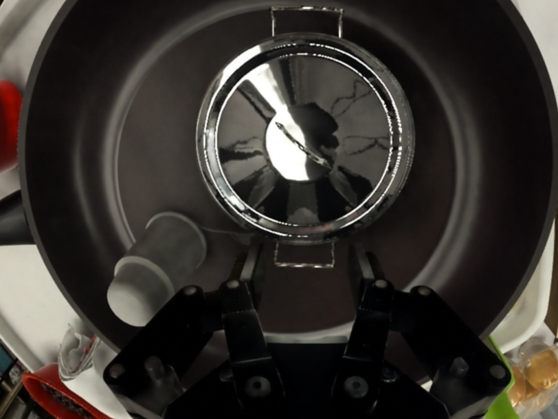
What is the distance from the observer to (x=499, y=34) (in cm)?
9.3

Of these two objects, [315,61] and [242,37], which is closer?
[315,61]

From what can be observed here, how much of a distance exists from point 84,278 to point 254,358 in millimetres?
163

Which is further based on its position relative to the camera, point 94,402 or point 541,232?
point 94,402

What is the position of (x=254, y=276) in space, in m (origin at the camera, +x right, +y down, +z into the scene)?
(-0.011, 0.031, 0.133)

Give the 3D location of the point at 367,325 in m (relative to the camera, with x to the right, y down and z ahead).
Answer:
(0.029, 0.039, 0.091)

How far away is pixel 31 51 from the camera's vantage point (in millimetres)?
151

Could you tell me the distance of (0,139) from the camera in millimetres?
148

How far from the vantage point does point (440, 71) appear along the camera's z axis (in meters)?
0.137

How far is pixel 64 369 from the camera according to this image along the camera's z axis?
0.200m

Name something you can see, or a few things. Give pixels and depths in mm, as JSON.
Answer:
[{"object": "steel pot", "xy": [339, 21], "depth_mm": 109}]

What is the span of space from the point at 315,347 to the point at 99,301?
0.171 meters

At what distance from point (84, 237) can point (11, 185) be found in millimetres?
120

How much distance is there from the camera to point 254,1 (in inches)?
5.31

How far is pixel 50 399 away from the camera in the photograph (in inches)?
11.51

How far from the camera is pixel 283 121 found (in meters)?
0.123

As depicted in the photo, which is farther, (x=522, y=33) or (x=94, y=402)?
(x=94, y=402)

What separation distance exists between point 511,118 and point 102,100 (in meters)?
0.240
